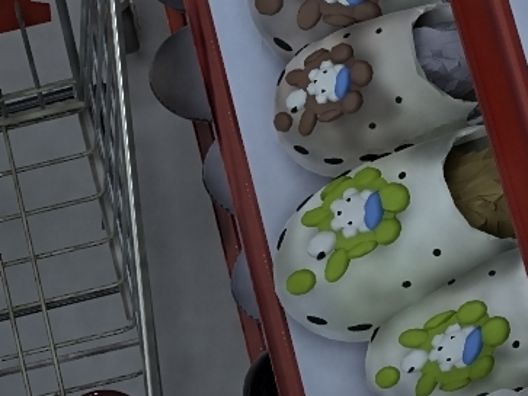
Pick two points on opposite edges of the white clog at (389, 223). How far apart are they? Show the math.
Physical size ~ 7.9 cm
Opposite edges: (355, 169), (432, 292)
Size in the image = sqrt((432 - 355)**2 + (292 - 169)**2) = 145 px
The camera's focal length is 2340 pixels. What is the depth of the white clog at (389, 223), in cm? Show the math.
Depth = focal length * physical size / size in the image = 2340 * 7.9 / 145 = 127.5 cm
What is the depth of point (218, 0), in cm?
135.9
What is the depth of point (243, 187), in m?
1.336
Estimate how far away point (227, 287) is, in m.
2.029
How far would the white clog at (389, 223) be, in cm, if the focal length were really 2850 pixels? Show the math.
Depth = focal length * physical size / size in the image = 2850 * 7.9 / 145 = 155.3 cm
